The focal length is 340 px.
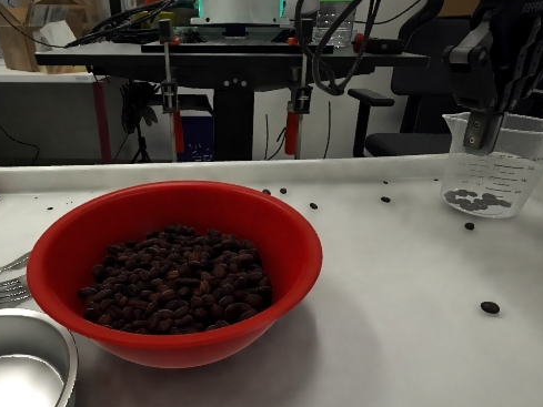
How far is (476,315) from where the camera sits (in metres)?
0.25

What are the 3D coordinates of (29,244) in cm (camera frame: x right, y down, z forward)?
(-20.7, 3.5, 26.4)

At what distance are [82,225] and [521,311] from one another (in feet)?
0.97

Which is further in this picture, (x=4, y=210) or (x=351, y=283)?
(x=4, y=210)

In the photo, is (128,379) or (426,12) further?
(426,12)

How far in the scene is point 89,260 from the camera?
8.32 inches

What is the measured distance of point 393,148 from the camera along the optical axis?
1.35 metres

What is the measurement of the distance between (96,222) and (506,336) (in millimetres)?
270

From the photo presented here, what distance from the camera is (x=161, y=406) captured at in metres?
0.16

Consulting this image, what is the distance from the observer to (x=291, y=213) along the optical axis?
0.23 metres

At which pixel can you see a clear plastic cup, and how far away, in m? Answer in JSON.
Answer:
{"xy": [524, 165], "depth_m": 0.334}

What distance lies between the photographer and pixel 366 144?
1494 millimetres

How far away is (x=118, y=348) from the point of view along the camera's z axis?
14.1 centimetres

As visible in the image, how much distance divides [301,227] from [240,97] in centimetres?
45.5

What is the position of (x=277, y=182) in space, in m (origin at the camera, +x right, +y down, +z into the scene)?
(0.003, -0.025, 0.412)

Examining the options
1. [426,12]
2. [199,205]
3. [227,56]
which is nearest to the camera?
[199,205]

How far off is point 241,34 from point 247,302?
40.36 inches

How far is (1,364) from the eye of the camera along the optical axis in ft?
0.54
